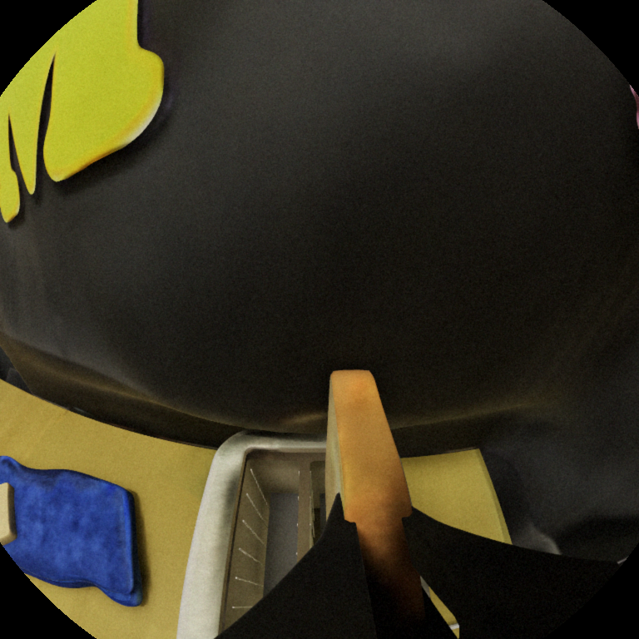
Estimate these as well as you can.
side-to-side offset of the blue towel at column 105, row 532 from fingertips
26 cm left
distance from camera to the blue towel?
About 16 cm
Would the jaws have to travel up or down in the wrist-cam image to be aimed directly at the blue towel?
Down
